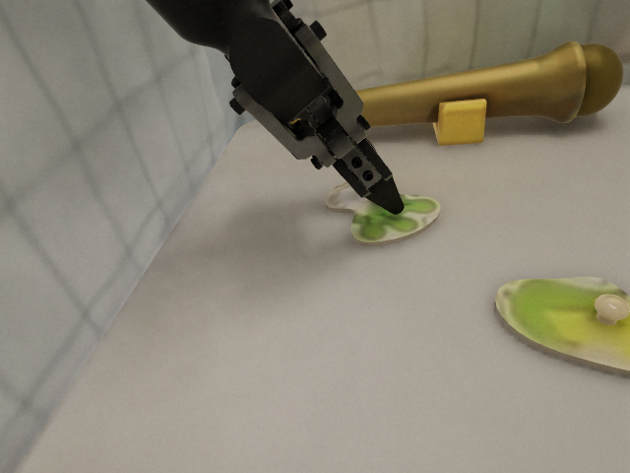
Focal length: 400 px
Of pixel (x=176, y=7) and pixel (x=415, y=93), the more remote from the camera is pixel (x=415, y=93).
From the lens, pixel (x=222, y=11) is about 14.7 centimetres away.
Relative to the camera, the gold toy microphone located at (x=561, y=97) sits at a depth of 27.4 centimetres.
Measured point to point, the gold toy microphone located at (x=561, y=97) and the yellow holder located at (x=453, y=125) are 7.2 centimetres apart.
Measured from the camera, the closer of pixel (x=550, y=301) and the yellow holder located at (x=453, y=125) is pixel (x=550, y=301).
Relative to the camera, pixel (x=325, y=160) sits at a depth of 17.8 centimetres.
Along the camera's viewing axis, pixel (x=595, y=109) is 28.0 centimetres out.
